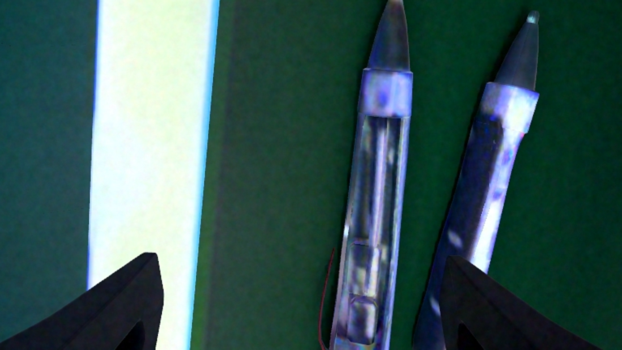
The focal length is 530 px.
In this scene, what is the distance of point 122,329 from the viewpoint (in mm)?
94

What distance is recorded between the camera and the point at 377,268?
0.230m

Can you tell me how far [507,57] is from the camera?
0.227 meters

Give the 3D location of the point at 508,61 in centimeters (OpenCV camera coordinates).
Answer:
(8.5, -4.8, 22.6)

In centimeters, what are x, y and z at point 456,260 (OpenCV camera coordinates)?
(3.0, 1.8, 11.1)

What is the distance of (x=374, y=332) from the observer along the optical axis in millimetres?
235

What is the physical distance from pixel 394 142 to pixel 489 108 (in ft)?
0.144

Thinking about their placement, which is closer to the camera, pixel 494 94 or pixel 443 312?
pixel 443 312

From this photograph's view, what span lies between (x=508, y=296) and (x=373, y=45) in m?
0.140

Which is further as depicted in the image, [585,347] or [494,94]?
[494,94]

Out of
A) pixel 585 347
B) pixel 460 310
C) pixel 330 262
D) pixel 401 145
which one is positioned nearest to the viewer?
pixel 585 347

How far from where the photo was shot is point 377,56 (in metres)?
0.209

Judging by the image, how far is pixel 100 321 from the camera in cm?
8.5

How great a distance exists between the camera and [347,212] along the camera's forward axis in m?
0.227

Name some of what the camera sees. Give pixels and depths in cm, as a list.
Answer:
- pen housing [378,169]: 22.2 cm

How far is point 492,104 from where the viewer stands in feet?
0.742
